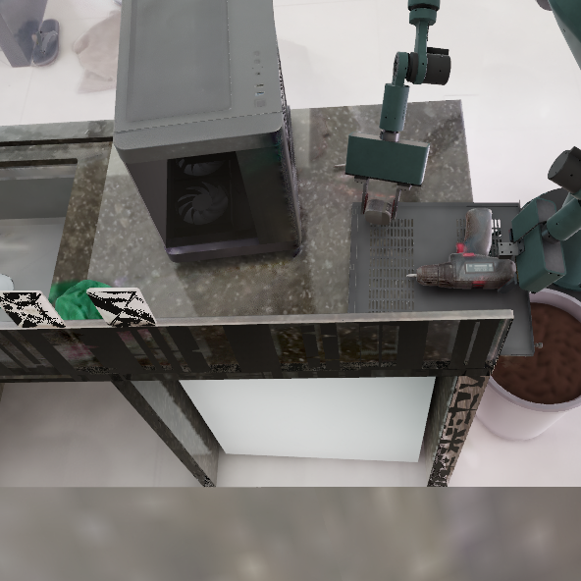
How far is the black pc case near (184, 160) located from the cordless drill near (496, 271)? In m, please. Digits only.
0.61
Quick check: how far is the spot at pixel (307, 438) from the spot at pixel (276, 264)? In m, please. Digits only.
0.73
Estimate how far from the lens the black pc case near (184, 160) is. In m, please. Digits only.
1.20
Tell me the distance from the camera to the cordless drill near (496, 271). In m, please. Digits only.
1.33
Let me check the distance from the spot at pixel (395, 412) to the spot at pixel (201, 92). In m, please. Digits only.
0.95
